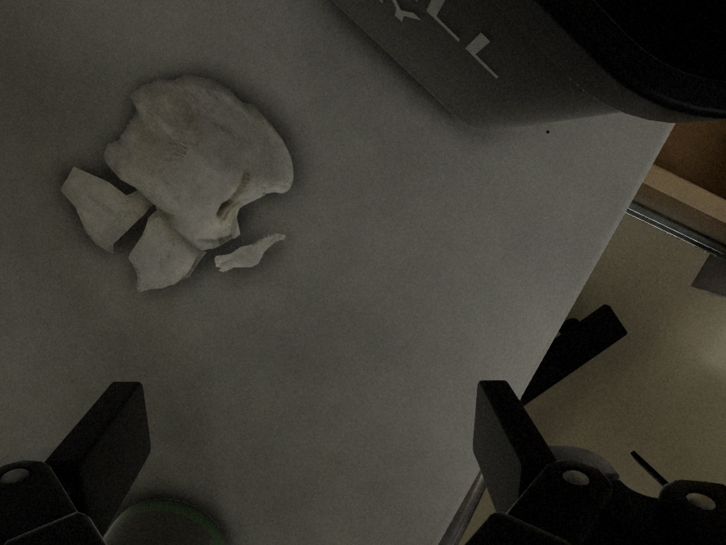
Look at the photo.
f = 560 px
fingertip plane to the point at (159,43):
13 cm
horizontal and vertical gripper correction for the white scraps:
left by 6 cm, up by 6 cm
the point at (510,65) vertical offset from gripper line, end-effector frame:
up by 8 cm
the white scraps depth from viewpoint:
24 cm
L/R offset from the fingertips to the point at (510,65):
right by 5 cm
